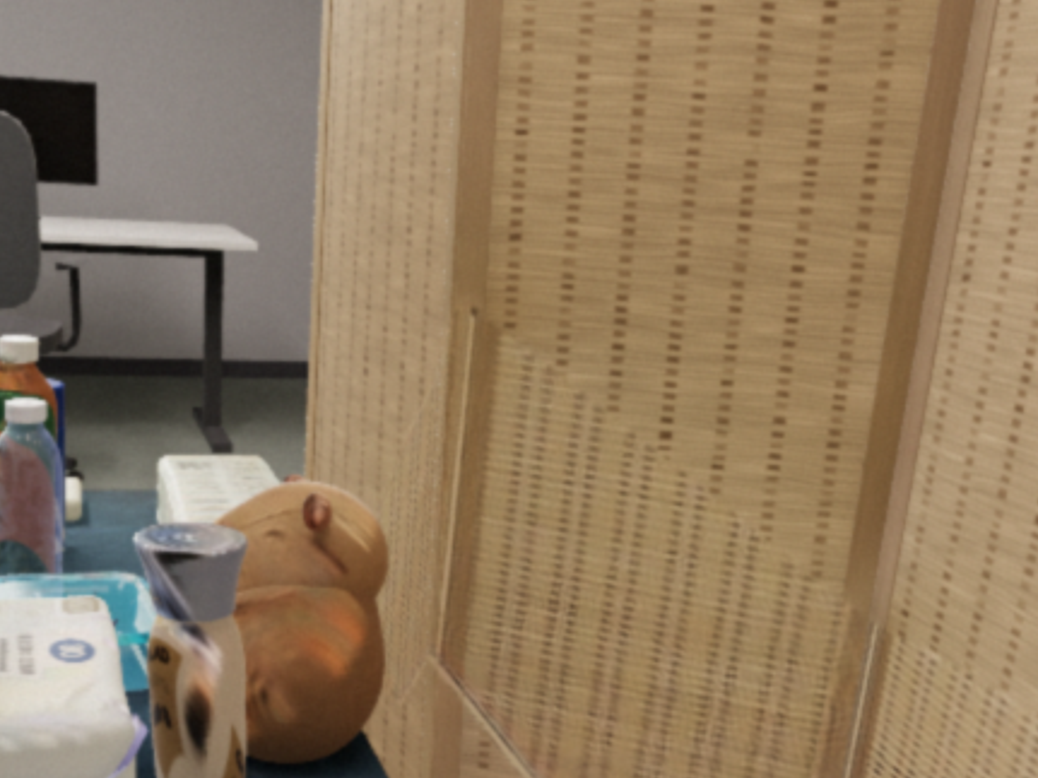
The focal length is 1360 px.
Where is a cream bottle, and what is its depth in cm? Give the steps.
Location: (198, 767)
Edges: (151, 716), (245, 716)
Span in the image = 245 − 151 = 94 px
Actual span ≈ 5.0 cm
Depth = focal length × actual span / span in the image = 1360 × 5.0 / 94 = 72.3 cm
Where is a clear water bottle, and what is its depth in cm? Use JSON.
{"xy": [18, 492], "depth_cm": 102.2}
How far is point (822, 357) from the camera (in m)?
1.498
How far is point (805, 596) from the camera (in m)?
1.580
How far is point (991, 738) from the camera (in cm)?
135.7
